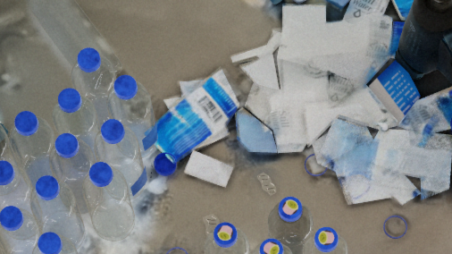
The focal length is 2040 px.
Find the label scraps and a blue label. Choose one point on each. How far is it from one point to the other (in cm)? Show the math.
Label scraps: pixel (369, 177), depth: about 264.6 cm
Blue label: pixel (402, 91), depth: about 267.8 cm
Difference across the image: about 12.2 cm
Depth difference = 267.8 - 264.6 = 3.2 cm
Straight-line distance = sqrt(difference across the image^2 + depth difference^2) = sqrt(12.2^2 + 3.2^2) = 12.6 cm
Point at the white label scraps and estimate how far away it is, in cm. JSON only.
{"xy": [302, 123], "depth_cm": 266.8}
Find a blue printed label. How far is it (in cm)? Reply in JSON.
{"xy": [201, 121], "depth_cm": 267.4}
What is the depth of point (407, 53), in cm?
263.6
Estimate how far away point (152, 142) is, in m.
2.630
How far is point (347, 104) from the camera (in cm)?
266.9
